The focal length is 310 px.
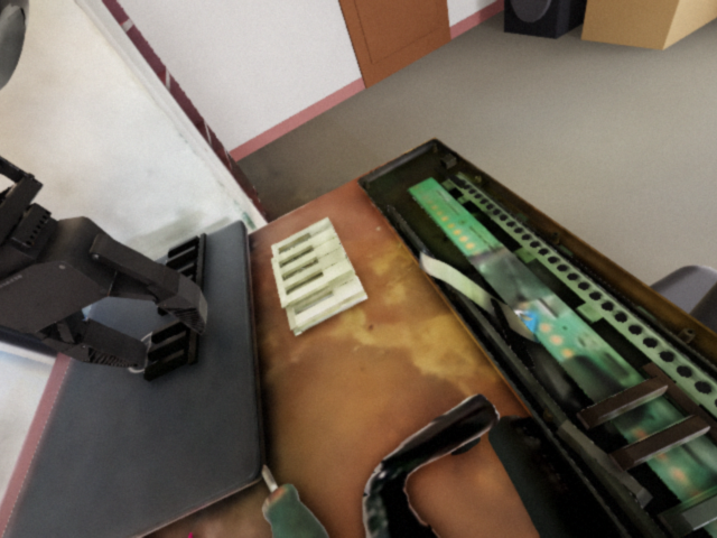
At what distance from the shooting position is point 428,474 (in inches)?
8.65

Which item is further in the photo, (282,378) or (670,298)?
(670,298)

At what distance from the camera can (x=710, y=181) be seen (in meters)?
1.08

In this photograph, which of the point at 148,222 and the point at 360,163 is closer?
the point at 148,222

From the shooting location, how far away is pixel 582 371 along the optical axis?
209 millimetres

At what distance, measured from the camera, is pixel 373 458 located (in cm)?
23.8

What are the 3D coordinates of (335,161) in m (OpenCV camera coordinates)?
(-0.140, -0.696, 2.053)

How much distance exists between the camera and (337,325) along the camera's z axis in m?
0.33

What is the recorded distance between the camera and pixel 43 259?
0.728 ft

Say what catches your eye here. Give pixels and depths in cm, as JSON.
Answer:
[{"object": "long green circuit board", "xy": [521, 299], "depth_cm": 25.5}, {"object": "green stubby screwdriver", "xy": [276, 511], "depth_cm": 21.7}, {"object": "green perforated bar", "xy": [599, 308], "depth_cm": 23.4}, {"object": "black plastic bag", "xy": [512, 437], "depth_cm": 21.4}]

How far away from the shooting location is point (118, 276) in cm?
27.7

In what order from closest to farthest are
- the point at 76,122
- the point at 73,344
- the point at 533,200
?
the point at 73,344 < the point at 76,122 < the point at 533,200

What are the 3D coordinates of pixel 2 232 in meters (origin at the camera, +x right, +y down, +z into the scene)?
(-0.225, -0.023, 0.210)

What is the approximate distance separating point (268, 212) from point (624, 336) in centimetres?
192.4

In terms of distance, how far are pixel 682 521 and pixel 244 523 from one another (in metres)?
0.27

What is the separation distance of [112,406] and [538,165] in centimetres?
165.2

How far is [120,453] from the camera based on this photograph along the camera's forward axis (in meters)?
0.29

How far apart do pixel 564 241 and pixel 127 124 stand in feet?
1.70
